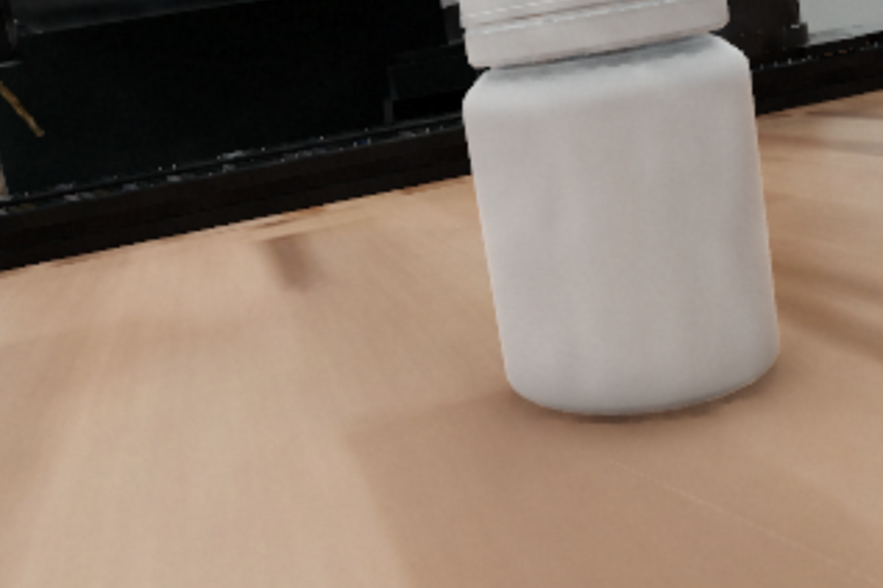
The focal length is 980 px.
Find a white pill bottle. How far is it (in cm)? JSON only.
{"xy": [683, 313], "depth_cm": 13.2}
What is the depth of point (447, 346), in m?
0.181
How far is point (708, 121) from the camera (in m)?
0.130
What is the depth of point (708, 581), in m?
0.096
